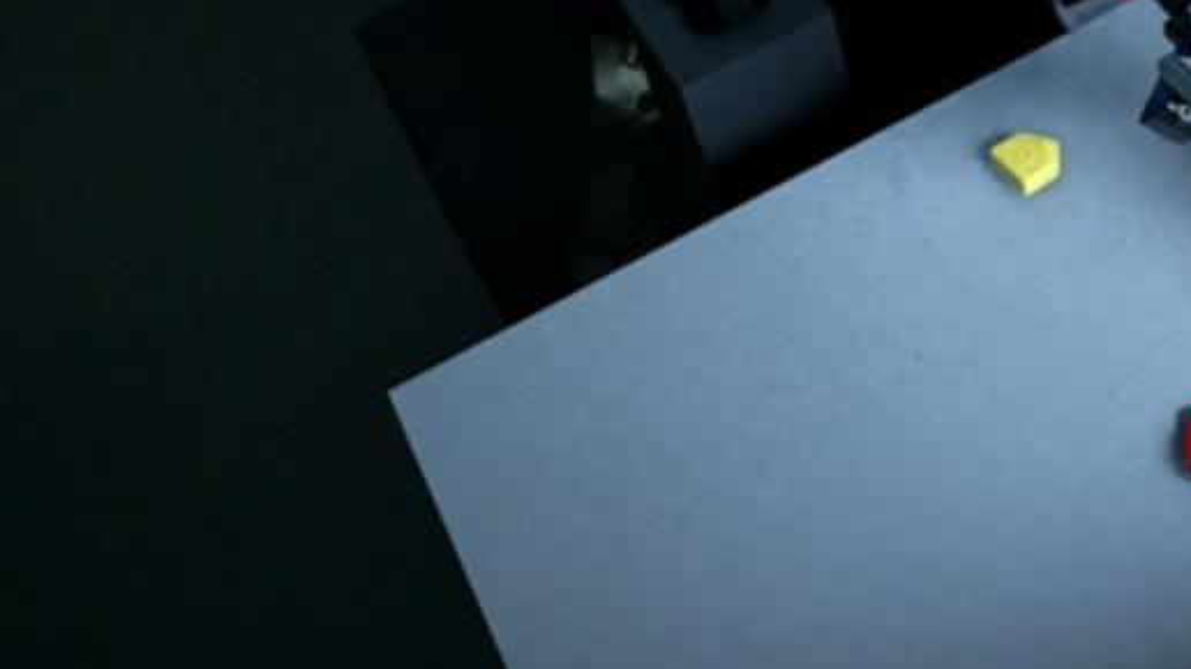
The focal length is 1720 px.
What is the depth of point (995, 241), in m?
1.23
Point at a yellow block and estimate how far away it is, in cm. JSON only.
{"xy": [1037, 169], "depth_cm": 123.6}
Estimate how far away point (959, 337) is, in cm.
118.9
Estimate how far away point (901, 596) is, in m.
1.09
